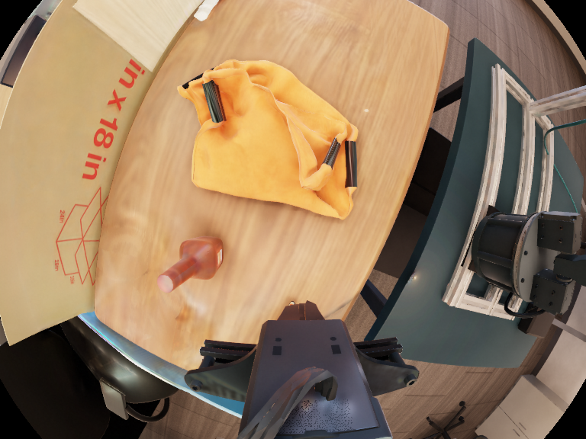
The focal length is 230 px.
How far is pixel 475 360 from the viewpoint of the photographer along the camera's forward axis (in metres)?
0.27

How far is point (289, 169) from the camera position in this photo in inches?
8.56

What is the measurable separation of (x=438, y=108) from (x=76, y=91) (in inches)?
25.95

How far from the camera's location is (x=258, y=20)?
0.21 m

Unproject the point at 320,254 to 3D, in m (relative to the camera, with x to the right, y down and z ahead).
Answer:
(0.030, 0.038, 0.241)

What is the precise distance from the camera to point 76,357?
1.603ft

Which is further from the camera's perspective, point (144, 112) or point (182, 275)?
point (144, 112)

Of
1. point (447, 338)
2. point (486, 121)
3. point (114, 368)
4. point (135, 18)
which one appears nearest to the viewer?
point (135, 18)

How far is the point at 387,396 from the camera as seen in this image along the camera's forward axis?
3.729ft

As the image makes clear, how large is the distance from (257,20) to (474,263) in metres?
0.40

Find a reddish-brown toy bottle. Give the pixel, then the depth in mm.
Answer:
(207, 250), 191 mm

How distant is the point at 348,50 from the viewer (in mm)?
216

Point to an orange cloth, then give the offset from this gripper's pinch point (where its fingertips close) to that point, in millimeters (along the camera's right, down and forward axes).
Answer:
[239, 150], offset (-56, -130, 75)

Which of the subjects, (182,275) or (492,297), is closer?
(182,275)

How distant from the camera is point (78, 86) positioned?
126mm

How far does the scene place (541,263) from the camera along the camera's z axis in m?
0.14

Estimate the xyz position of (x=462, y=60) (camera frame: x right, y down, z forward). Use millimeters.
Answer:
(1064, -997, 911)

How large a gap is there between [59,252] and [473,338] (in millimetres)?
606

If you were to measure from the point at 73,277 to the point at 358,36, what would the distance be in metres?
0.48
